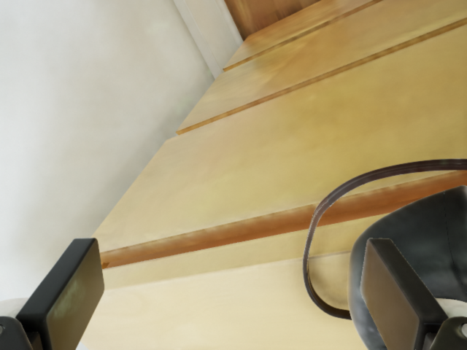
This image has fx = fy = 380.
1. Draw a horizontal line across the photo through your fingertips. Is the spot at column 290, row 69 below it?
no
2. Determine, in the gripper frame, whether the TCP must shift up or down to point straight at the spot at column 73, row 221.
down
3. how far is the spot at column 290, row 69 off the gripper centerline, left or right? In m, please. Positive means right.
0.072
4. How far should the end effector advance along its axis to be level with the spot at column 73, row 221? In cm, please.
25.3
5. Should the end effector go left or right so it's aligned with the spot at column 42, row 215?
left
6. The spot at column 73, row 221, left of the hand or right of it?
left
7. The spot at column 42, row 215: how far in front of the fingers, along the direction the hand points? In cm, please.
22.9
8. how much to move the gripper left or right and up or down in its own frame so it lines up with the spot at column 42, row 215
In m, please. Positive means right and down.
-0.194, 0.107
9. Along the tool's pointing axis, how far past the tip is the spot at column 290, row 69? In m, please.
0.380
